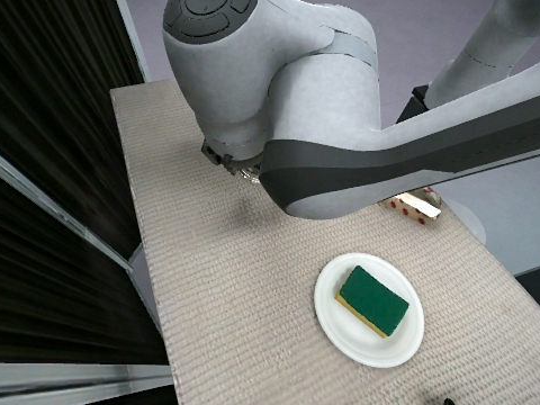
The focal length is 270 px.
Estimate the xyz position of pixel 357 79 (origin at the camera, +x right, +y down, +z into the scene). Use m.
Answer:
(0.063, -0.090, 0.200)

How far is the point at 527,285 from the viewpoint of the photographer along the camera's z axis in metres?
0.61

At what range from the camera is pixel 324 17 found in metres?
0.20

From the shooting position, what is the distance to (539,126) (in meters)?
0.13

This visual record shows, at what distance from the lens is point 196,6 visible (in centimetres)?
17.7

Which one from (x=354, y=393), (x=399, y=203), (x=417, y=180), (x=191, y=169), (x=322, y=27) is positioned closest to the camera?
(x=417, y=180)

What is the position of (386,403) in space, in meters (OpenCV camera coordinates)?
(0.165, 0.286, 0.392)

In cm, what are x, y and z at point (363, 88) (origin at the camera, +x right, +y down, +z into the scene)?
(6.8, -8.4, 20.2)

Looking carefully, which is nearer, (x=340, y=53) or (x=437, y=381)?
(x=340, y=53)

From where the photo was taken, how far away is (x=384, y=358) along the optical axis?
1.343ft

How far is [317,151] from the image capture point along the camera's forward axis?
0.597ft

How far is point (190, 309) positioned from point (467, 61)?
0.78 meters

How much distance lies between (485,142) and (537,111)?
22 mm

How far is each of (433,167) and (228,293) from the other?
37.7cm

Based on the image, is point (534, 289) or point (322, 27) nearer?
point (322, 27)

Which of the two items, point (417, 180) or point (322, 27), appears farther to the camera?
point (322, 27)

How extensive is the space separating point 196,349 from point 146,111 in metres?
0.55

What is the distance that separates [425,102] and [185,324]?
780 mm

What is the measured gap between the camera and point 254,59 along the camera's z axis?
7.65 inches

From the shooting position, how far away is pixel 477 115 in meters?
0.14

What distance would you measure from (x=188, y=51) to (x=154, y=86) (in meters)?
0.63

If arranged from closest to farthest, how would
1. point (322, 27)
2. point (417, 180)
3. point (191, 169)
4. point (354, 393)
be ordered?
point (417, 180) → point (322, 27) → point (354, 393) → point (191, 169)

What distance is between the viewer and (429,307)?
467mm
